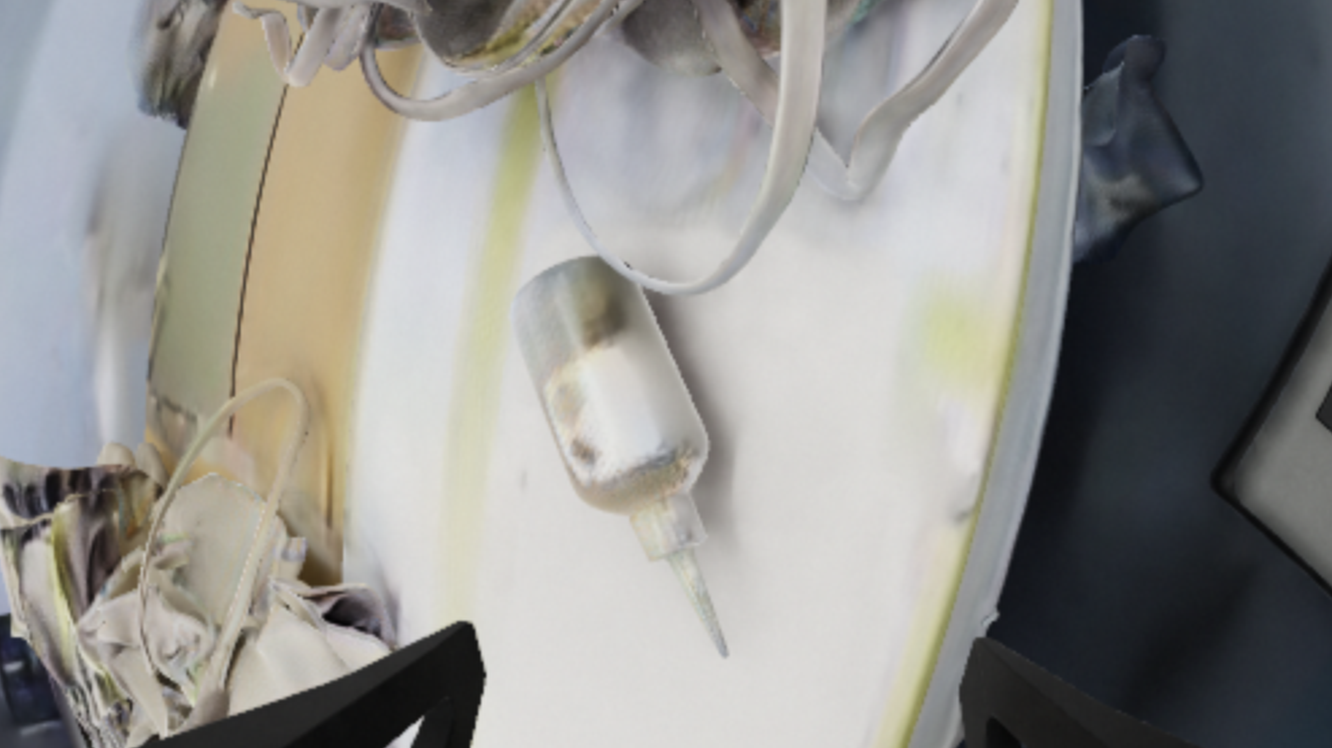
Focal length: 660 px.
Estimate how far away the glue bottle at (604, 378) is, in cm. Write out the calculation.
True size ≈ 10.5 cm
Opposite edges: (557, 265), (656, 502)
Size in the image = √((656 - 557)² + (502 - 265)²) = 257 px
Depth = focal length × true size / size in the image = 660 × 10.5 / 257 = 27.0 cm
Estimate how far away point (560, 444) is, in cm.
26.0
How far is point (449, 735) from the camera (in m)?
0.10
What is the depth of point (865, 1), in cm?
23.4
